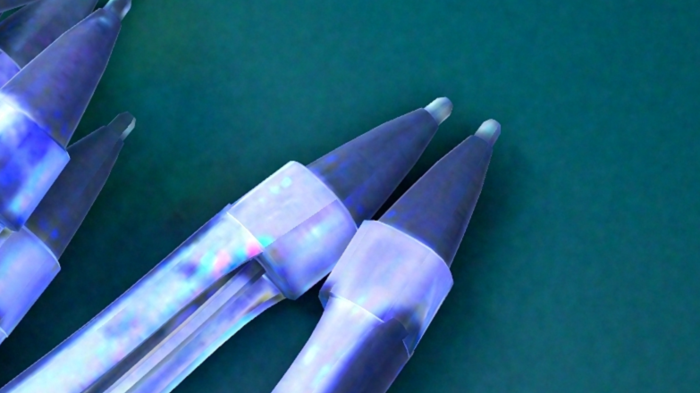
What distance separates the pen housing at <361, 329> from the camera?
approx. 373 mm
How long would a straight line from the point at <388, 268> to the pen housing at <361, 329> be?
approx. 13 mm
Calculate the distance from the point at <333, 261> to the point at <3, 144>.
approx. 69 mm
Compute the depth of the point at <222, 297> in camera coordinates.
approx. 388 mm
Estimate, in the real 3D scene, the distance from the point at <111, 11> to the point at <222, 297>.
approx. 61 mm
depth of the point at <3, 144>
approx. 371 mm
Can you tell how far the point at <111, 11> is from the camera?
approx. 387 mm
How far is the point at <353, 332> from where the picture was taken?
approx. 372 mm
